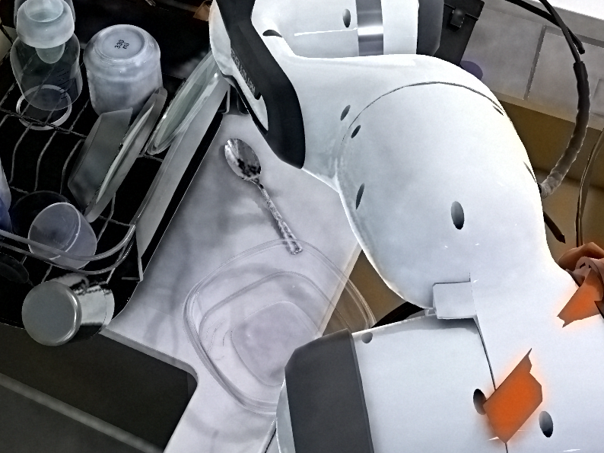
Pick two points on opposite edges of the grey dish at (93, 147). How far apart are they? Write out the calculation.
True size ≈ 10.2 cm
Edges: (75, 200), (118, 110)
Size in pixels = √((118 - 75)² + (200 - 110)²) = 100 px
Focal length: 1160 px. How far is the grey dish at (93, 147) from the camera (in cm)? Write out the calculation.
Distance = focal length · true size / size in pixels = 1160 · 10.2 / 100 = 118.3 cm
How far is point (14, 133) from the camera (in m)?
1.367
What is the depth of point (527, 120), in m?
1.482
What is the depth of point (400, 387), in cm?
57.4
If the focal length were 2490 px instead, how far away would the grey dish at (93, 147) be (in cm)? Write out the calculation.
Distance = focal length · true size / size in pixels = 2490 · 10.2 / 100 = 254.0 cm
